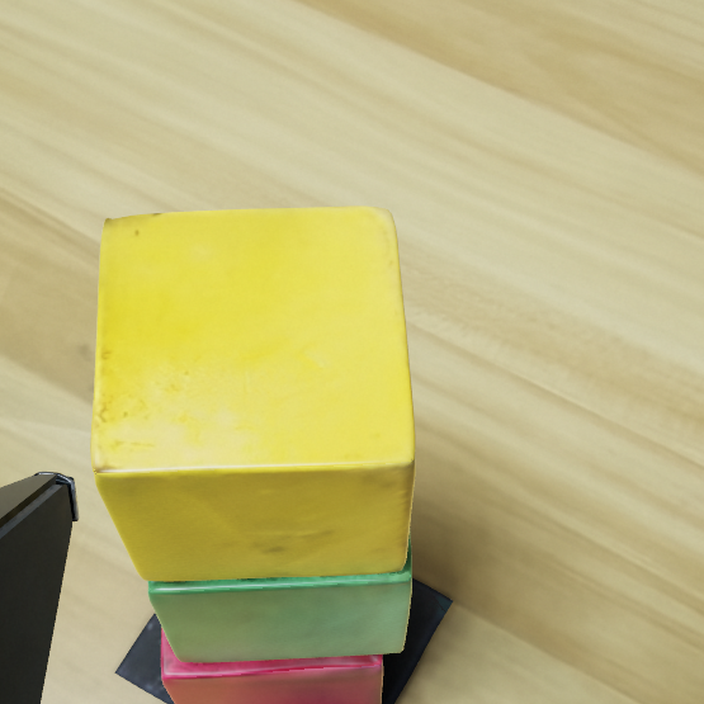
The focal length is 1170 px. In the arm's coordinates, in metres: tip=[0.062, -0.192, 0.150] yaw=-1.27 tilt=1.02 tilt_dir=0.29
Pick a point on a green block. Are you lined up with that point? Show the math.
Green block: at (325, 615)
Where the gripper would land, going straight down: below the image
Offset right in the image ≈ -0.015 m
Offset up in the image ≈ 0.010 m
Image right, in the arm's axes = (cos(yaw), sin(yaw)) = (cos(-1.27), sin(-1.27)) = (0.296, -0.955)
Image up, in the arm's axes = (-sin(yaw), cos(yaw)) = (0.955, 0.296)
Move = offset right * image right + offset up * image up = -0.015 * (0.296, -0.955) + 0.010 * (0.955, 0.296) = (0.005, 0.017) m
New position = tip + move = (0.062, -0.192) + (0.005, 0.017) = (0.067, -0.175) m
Length of the move = sqrt(0.005^2 + 0.017^2) = 0.018 m
Lined up (within 0.02 m)? 0.018 < 0.02, so yes
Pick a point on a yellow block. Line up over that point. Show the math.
Yellow block: at (236, 444)
Where the gripper would land, going straight down: below the image
Offset right in the image ≈ -0.025 m
Offset up in the image ≈ 0.014 m
Image right, in the arm's axes = (cos(yaw), sin(yaw)) = (cos(-1.27), sin(-1.27)) = (0.296, -0.955)
Image up, in the arm's axes = (-sin(yaw), cos(yaw)) = (0.955, 0.296)
Move = offset right * image right + offset up * image up = -0.025 * (0.296, -0.955) + 0.014 * (0.955, 0.296) = (0.006, 0.028) m
New position = tip + move = (0.062, -0.192) + (0.006, 0.028) = (0.068, -0.164) m
Length of the move = sqrt(0.006^2 + 0.028^2) = 0.029 m
Already lined up (within 0.02 m)? 0.029 >= 0.02, so no
